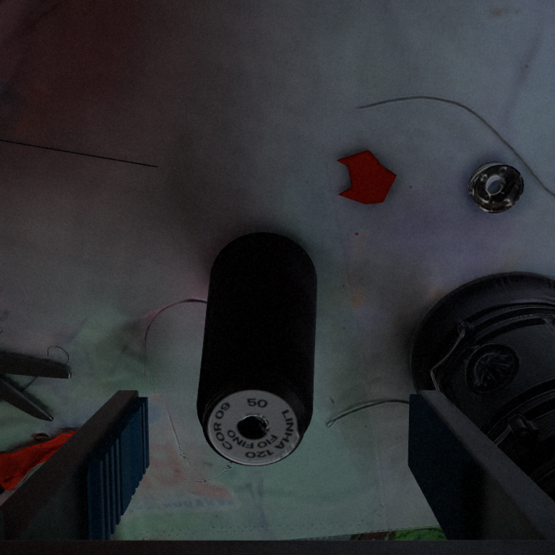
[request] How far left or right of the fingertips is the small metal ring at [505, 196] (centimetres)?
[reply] Maybe 10.1 centimetres right.
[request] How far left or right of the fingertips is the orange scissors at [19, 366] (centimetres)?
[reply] Maybe 13.5 centimetres left.
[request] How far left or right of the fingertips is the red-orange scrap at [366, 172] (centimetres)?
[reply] Maybe 3.9 centimetres right.
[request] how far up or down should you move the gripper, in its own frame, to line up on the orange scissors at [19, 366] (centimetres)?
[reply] It's 1.7 centimetres down.
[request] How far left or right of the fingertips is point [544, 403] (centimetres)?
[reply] Maybe 9.4 centimetres right.
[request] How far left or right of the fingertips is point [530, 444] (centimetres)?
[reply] Maybe 8.5 centimetres right.
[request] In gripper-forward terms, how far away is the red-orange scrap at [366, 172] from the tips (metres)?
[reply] Looks like 0.099 metres.
